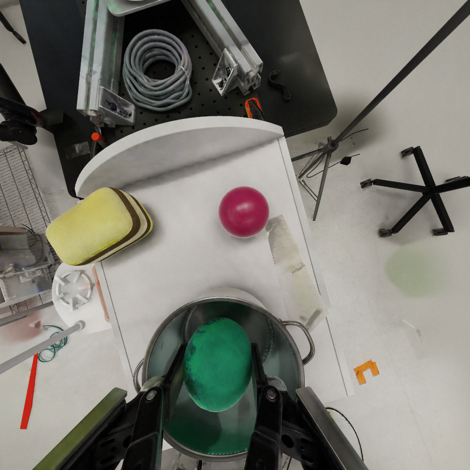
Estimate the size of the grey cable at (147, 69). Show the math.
Physical size ≈ 13.9 cm
Endpoints: (122, 70), (191, 69)
Size in the image = √((191 - 122)² + (70 - 69)²) = 69 px
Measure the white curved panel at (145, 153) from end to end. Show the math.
Physical size ≈ 18.4 cm
Endpoints: (79, 174), (257, 119)
Size in the image = √((257 - 79)² + (174 - 119)²) = 186 px
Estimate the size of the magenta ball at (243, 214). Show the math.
Physical size ≈ 4.6 cm
Endpoints: (243, 186), (243, 238)
Size in the image = 238 - 186 = 52 px
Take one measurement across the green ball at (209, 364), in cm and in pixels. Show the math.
Physical size ≈ 5.2 cm
Endpoints: (183, 364), (252, 364)
Size in the image = 252 - 183 = 69 px
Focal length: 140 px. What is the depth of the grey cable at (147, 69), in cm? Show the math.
Depth = focal length × physical size / size in the image = 140 × 13.9 / 69 = 28.2 cm
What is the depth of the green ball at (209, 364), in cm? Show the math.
Depth = focal length × physical size / size in the image = 140 × 5.2 / 69 = 10.6 cm
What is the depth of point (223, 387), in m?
0.090
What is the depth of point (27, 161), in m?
1.040
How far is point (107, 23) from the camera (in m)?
0.257
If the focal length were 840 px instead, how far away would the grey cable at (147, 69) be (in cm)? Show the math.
Depth = focal length × physical size / size in the image = 840 × 13.9 / 69 = 169.2 cm
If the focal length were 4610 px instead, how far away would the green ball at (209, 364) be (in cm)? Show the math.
Depth = focal length × physical size / size in the image = 4610 × 5.2 / 69 = 347.4 cm
